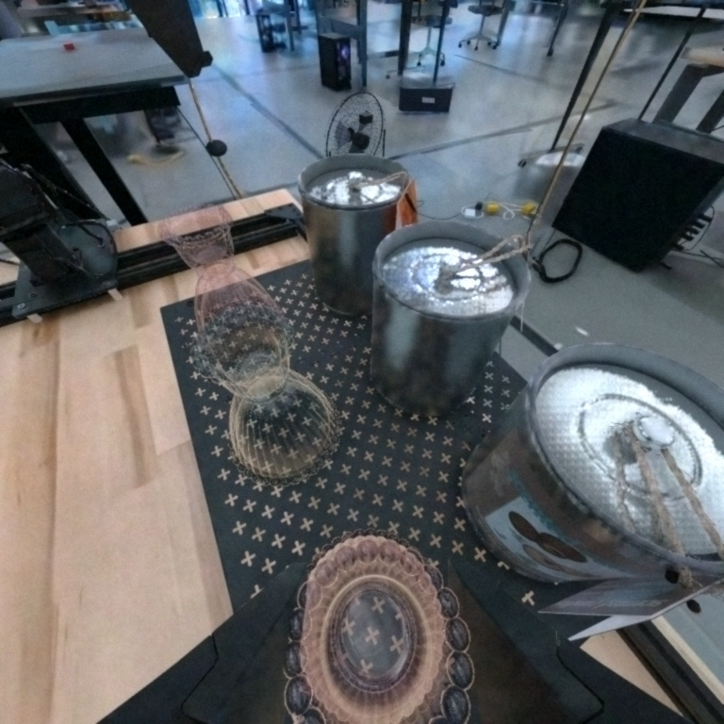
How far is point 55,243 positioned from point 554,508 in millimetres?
617

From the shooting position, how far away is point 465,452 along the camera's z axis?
191mm

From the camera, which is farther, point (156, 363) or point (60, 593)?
point (156, 363)

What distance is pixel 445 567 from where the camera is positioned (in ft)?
0.510

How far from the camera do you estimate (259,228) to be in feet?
1.916

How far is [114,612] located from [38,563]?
0.090 meters

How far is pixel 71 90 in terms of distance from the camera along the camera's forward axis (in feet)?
2.128

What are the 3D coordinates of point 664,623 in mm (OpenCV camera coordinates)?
(241, 209, 248)

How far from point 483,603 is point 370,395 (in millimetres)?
152

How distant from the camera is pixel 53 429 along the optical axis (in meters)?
0.348

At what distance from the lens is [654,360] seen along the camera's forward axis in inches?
4.71

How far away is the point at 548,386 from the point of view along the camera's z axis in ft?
0.394

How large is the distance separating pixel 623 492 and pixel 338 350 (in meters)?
0.180

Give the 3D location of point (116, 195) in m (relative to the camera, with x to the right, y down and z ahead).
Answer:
(-1.060, -0.718, 1.339)

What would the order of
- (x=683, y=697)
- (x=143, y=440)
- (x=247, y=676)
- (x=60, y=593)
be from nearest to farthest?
1. (x=247, y=676)
2. (x=683, y=697)
3. (x=60, y=593)
4. (x=143, y=440)

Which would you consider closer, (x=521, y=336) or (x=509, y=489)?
(x=509, y=489)

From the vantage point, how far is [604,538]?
3.53 inches

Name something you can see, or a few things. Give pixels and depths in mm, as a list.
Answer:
- silver metal can (426, 369): 163 mm
- black metal rack (550, 595): 148 mm
